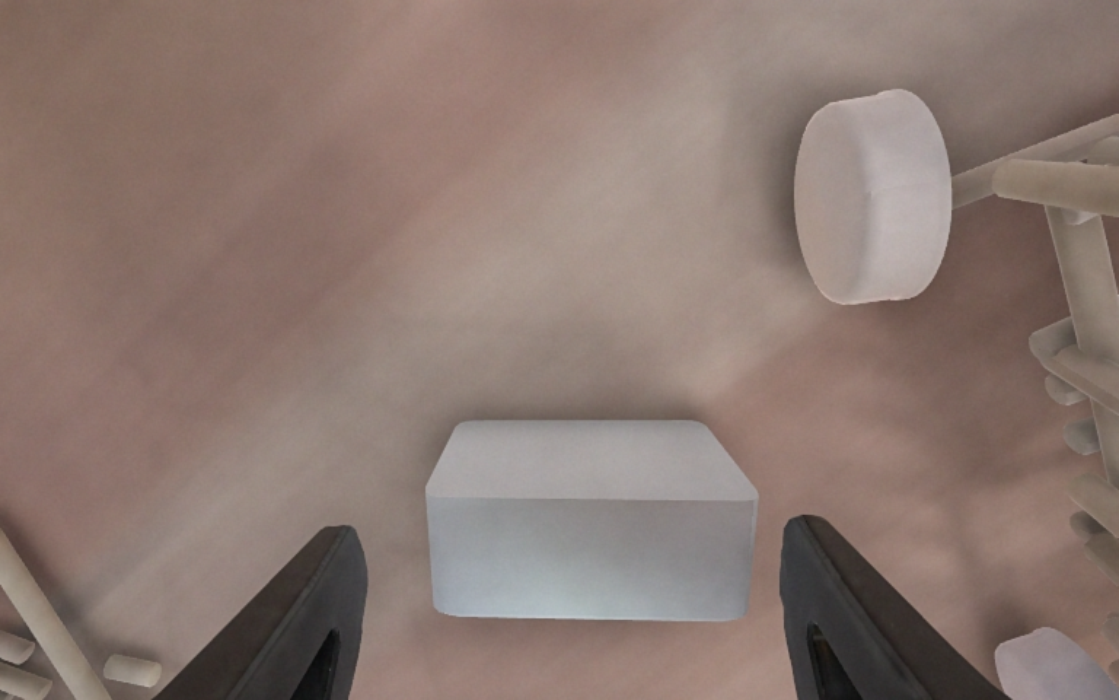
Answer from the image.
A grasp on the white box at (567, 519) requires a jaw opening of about 5.0 centimeters.
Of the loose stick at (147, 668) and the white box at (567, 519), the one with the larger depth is the loose stick.
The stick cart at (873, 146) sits 8.3 centimeters from the camera.
